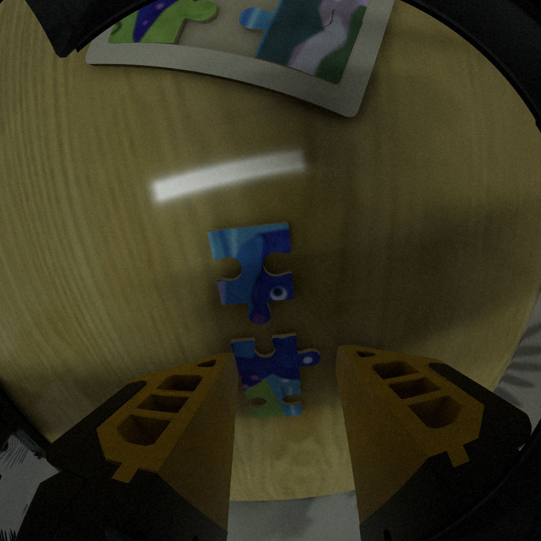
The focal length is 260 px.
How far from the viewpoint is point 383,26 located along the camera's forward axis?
0.055 metres

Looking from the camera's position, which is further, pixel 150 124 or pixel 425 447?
pixel 150 124

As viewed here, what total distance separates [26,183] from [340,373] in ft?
0.515

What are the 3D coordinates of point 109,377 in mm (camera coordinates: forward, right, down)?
(122, -93, 62)

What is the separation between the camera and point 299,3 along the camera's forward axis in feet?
0.172

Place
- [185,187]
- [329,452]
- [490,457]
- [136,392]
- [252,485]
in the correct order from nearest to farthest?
1. [490,457]
2. [136,392]
3. [185,187]
4. [329,452]
5. [252,485]

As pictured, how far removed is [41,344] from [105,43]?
0.546 feet

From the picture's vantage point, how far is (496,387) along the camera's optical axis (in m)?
0.140

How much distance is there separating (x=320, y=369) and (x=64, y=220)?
0.135 meters

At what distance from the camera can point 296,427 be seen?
0.454ft

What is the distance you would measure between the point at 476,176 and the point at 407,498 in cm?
11.3

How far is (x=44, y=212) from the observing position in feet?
0.273

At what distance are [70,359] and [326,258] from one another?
155 mm

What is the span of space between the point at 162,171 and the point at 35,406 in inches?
9.98

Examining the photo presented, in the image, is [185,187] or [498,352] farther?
[498,352]

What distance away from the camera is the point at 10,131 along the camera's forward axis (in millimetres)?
65

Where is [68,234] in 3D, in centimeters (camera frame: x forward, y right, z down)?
(8.8, -8.7, -1.6)

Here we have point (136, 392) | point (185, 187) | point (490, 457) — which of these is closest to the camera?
point (490, 457)

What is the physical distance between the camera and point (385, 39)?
61mm

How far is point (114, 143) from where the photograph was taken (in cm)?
7.5

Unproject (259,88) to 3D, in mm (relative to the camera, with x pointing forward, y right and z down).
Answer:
(70, -3, -59)

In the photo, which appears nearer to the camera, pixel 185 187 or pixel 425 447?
pixel 425 447

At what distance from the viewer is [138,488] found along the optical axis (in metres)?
0.026
